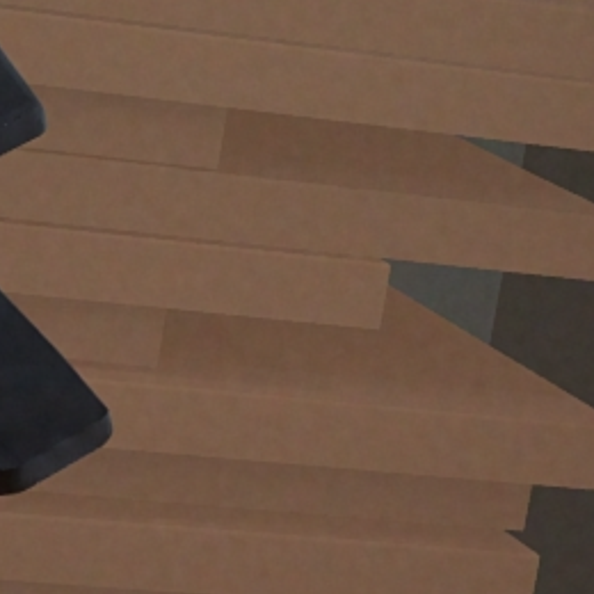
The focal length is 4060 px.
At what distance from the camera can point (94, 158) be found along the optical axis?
5.735 ft

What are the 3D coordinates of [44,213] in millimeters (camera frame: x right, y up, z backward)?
(-108, 36, -1744)

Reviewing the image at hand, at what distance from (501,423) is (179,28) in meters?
0.240

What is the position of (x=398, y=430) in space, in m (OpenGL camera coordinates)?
(0.045, -0.059, -1.806)

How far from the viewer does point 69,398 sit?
0.431 metres

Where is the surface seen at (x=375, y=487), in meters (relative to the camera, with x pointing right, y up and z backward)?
(0.036, -0.087, -1.850)

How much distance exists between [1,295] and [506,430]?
1.372 meters

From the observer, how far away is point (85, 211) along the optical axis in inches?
68.91

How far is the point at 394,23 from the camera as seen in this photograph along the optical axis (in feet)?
5.782

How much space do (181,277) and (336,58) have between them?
0.117 m

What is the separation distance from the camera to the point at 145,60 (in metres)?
1.719

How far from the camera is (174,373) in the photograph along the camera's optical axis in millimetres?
1795

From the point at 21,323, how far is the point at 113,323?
133.2cm

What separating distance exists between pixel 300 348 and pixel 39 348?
1.461m

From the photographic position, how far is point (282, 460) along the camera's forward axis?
70.47 inches

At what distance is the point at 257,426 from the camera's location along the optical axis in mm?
1782

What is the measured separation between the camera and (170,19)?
67.98 inches
